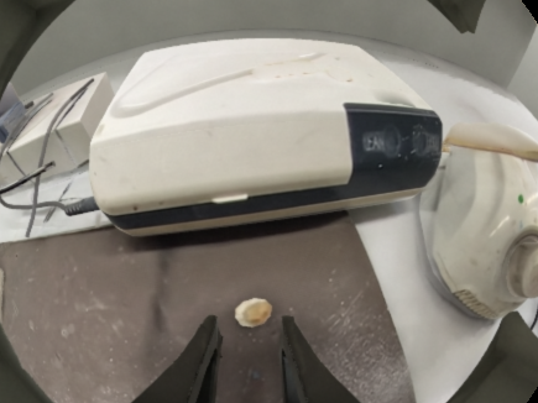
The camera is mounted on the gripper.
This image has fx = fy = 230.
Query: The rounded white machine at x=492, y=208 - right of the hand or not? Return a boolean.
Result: True
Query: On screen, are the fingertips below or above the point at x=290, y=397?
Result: In the frame, the fingertips are above the point at x=290, y=397.
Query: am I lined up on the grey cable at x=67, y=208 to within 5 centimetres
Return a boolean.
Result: False
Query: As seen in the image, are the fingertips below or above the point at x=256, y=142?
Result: In the image, the fingertips are below the point at x=256, y=142.
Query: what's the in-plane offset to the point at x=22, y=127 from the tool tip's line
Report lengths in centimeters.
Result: Roughly 21.6 centimetres to the left and 9.7 centimetres up.
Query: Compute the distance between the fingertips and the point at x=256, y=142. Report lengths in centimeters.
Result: 7.8 centimetres, roughly.
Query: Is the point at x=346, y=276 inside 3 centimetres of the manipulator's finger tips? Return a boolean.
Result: False
